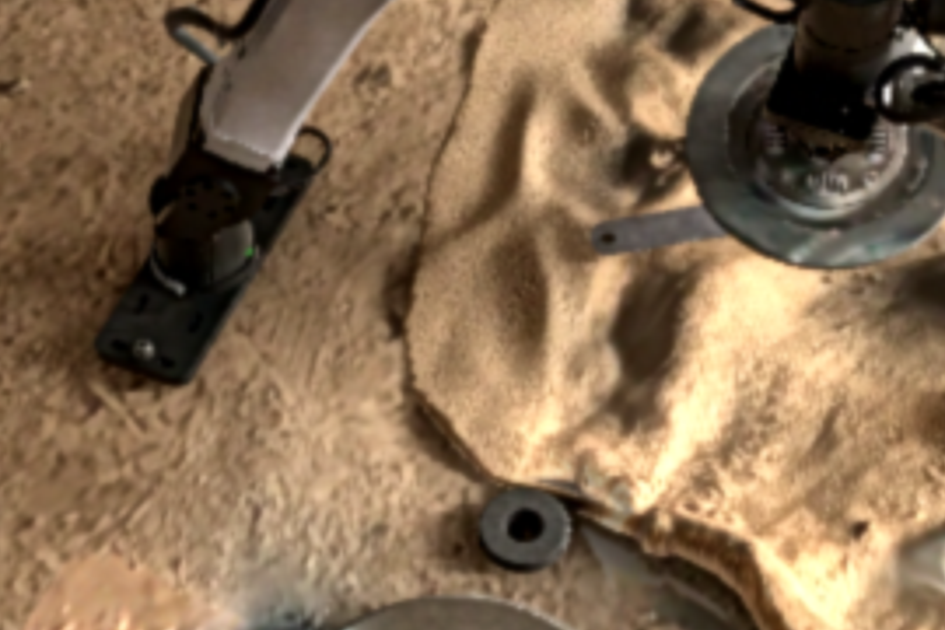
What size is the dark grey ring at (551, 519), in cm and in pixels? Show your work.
Actual span ~ 5.3 cm
Edge pixels: (480, 530), (566, 530)
Span in pixels = 566 - 480 = 86 px
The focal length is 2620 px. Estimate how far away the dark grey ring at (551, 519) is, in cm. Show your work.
Depth = focal length * actual span / span in pixels = 2620 * 5.3 / 86 = 161.5 cm
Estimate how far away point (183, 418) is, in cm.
168.3
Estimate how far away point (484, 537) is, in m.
1.627
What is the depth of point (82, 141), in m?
1.816
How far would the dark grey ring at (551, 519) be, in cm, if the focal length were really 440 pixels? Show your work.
Depth = focal length * actual span / span in pixels = 440 * 5.3 / 86 = 27.1 cm
